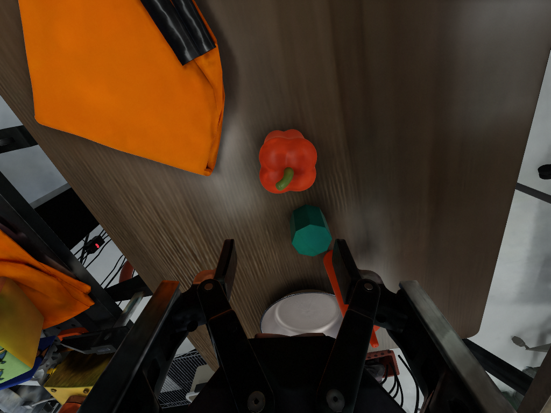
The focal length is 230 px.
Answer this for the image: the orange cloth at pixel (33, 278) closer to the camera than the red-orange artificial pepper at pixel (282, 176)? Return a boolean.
false
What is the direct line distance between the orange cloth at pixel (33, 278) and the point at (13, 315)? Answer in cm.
4.2cm
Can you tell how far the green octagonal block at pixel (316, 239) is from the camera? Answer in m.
0.230m
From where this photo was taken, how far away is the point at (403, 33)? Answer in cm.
18.2cm
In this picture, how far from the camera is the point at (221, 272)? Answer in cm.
13.2cm
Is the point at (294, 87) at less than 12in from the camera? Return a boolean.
true
